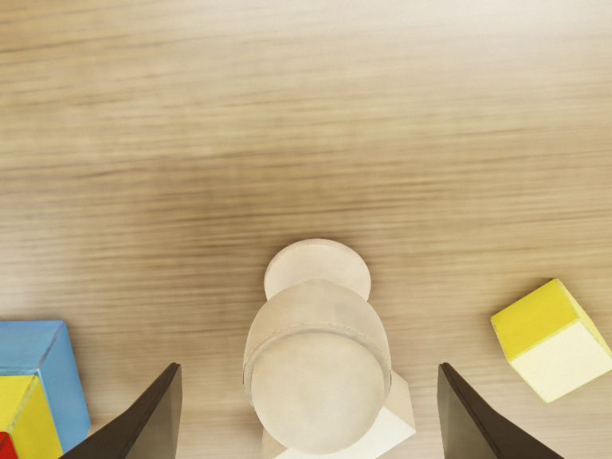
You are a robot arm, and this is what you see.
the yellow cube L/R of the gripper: Right
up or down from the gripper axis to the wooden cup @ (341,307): Up
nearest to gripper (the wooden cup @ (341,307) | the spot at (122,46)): The wooden cup @ (341,307)
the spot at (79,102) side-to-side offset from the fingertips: 0.078 m left
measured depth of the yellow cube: 0.223 m
